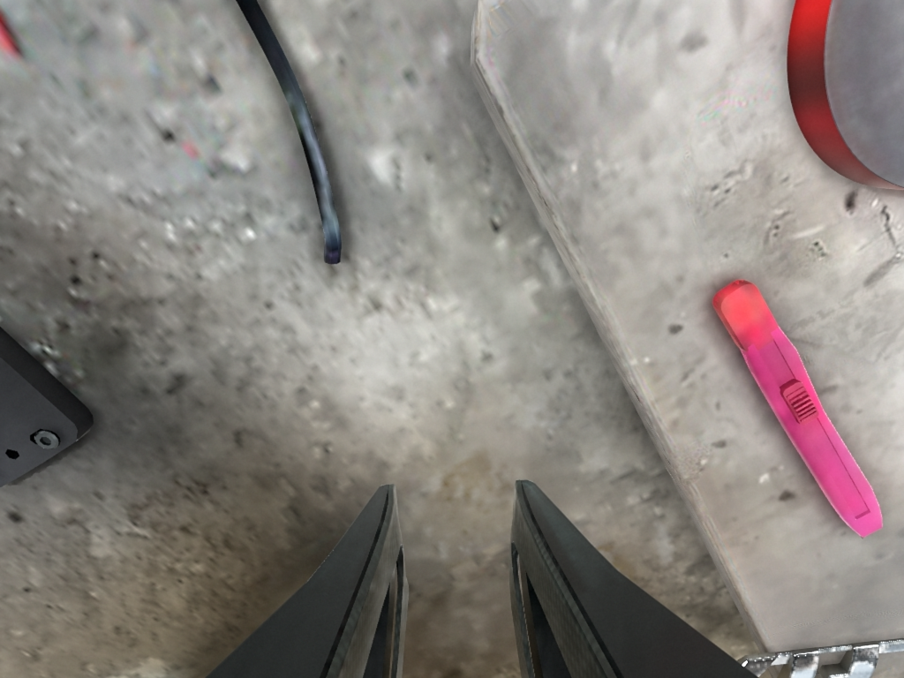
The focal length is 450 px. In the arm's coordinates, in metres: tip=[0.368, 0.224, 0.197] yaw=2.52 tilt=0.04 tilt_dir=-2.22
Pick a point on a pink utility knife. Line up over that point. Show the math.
Pink utility knife: pixel (778, 384)
Going straight down, the gripper lands at: (442, 330)
Error right in the image ≈ 0.118 m
Error up in the image ≈ -0.007 m
Image right, in the arm's axes = (cos(yaw), sin(yaw)) = (cos(2.52), sin(2.52)) = (-0.813, 0.582)
Image up, in the arm's axes = (-sin(yaw), cos(yaw)) = (-0.582, -0.813)
Move = error right * image right + error up * image up = 0.118 * (-0.813, 0.582) + (-0.007) * (-0.582, -0.813) = (-0.092, 0.074) m
New position = tip + move = (0.368, 0.224) + (-0.092, 0.074) = (0.276, 0.298) m
Distance to move = sqrt((-0.092)^2 + 0.074^2) = 0.118 m
Lined up before moving (within 0.02 m)? 0.118 >= 0.02, so no
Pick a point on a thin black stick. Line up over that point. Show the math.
Thin black stick: pixel (259, 33)
Going straight down, the gripper lands at: (442, 330)
Error right in the image ≈ -0.057 m
Error up in the image ≈ 0.108 m
Image right, in the arm's axes = (cos(yaw), sin(yaw)) = (cos(2.52), sin(2.52)) = (-0.813, 0.582)
Image up, in the arm's axes = (-sin(yaw), cos(yaw)) = (-0.582, -0.813)
Move = error right * image right + error up * image up = -0.057 * (-0.813, 0.582) + 0.108 * (-0.582, -0.813) = (-0.017, -0.121) m
New position = tip + move = (0.368, 0.224) + (-0.017, -0.121) = (0.351, 0.103) m
Distance to move = sqrt((-0.017)^2 + (-0.121)^2) = 0.122 m
Lined up before moving (within 0.02 m)? 0.122 >= 0.02, so no
